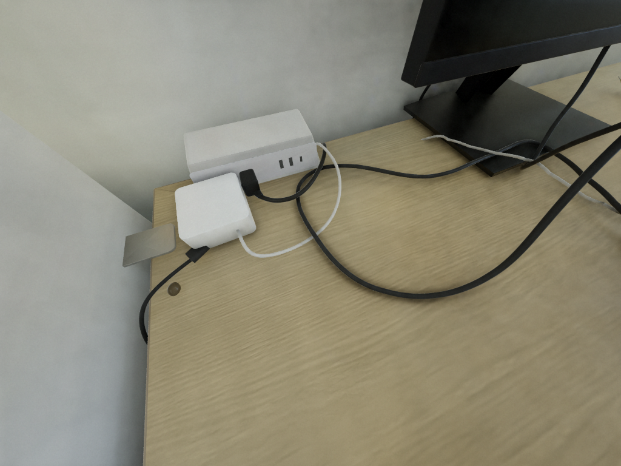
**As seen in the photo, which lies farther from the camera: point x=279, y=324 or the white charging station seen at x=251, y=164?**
white charging station seen at x=251, y=164

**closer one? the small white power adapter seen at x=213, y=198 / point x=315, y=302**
point x=315, y=302

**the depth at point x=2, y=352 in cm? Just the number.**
12

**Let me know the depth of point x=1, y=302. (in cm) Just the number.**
13

